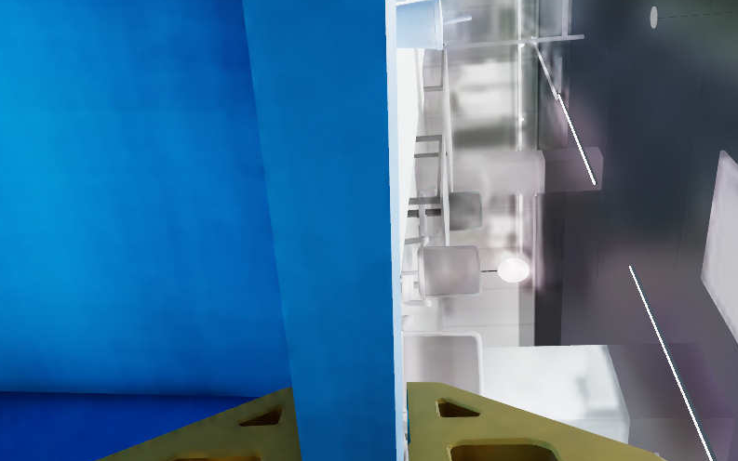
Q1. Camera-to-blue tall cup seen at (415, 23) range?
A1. about 1159 mm

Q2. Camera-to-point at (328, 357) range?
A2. about 38 mm

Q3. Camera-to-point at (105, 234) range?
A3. about 206 mm

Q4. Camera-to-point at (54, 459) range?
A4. about 219 mm

